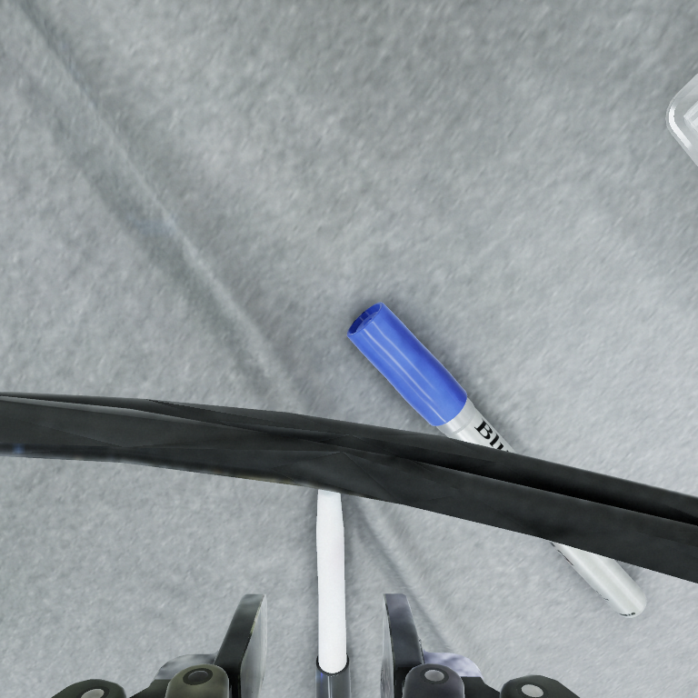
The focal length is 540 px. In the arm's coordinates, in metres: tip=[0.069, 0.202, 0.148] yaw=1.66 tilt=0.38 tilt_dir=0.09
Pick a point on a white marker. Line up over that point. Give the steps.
White marker: at (331, 593)
Going straight down, the gripper lands at: (330, 519)
Error right in the picture ≈ 0.000 m
Error up in the picture ≈ -0.034 m
Picture right, in the arm's axes = (cos(yaw), sin(yaw)) = (cos(1.66), sin(1.66)) = (-0.089, 0.996)
Picture up, in the arm's axes = (-sin(yaw), cos(yaw)) = (-0.996, -0.089)
Move = error right · picture right + error up · picture up = 0.000 · (-0.089, 0.996) + (-0.034) · (-0.996, -0.089) = (0.034, 0.003) m
New position = tip + move = (0.069, 0.202) + (0.034, 0.003) = (0.103, 0.205) m
Length of the move = √(0.034² + 0.003²) = 0.034 m
Already lined up (within 0.02 m)? 0.034 ≥ 0.02, so no
